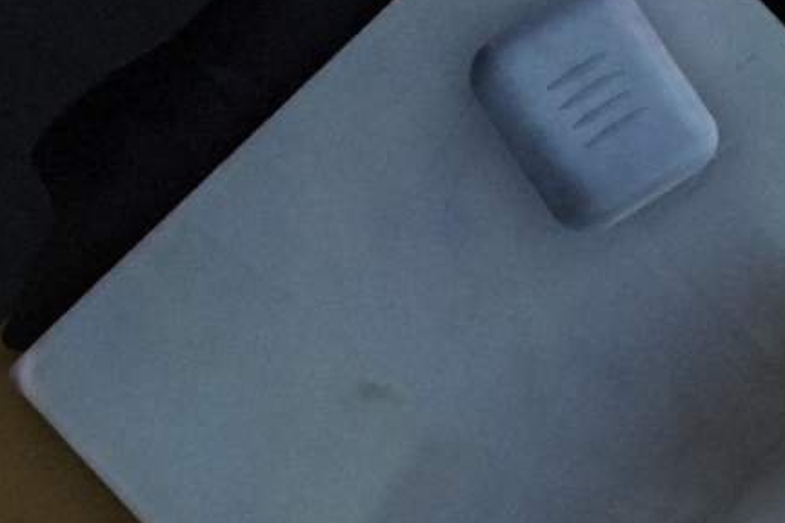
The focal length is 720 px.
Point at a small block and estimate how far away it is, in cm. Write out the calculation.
Position in the image: (640, 111)
Edge pixels: (532, 12), (653, 199)
Span in the image = √((653 - 532)² + (199 - 12)²) = 223 px
Actual span ≈ 5.0 cm
Depth = focal length · actual span / span in the image = 720 · 5.0 / 223 = 16.1 cm
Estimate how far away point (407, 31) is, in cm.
18.2
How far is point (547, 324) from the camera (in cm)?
17.9
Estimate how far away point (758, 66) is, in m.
0.180
